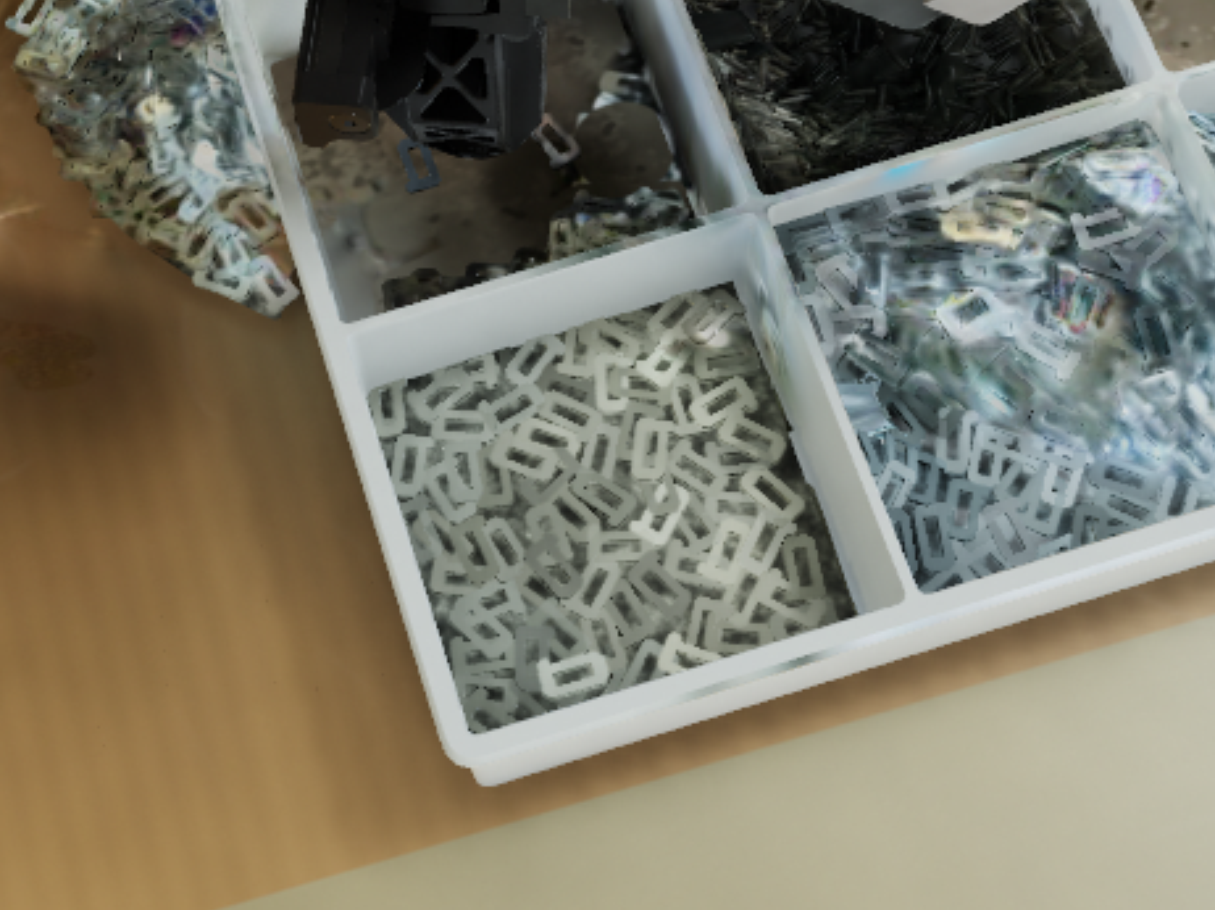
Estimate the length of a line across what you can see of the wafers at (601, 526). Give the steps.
Actual size ≈ 4.6 cm
Edges: (488, 444), (695, 594)
Size in pixels = √((695 - 488)² + (594 - 444)²) = 256 px
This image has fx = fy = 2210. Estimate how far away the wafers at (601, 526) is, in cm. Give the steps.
Distance from the camera = focal length × actual size / size in pixels = 2210 × 4.6 / 256 = 39.7 cm
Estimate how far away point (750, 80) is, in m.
0.41
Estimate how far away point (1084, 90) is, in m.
0.40
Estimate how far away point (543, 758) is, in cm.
38.2
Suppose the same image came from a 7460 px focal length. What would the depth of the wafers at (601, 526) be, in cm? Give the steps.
Distance from the camera = focal length × actual size / size in pixels = 7460 × 4.6 / 256 = 134.0 cm
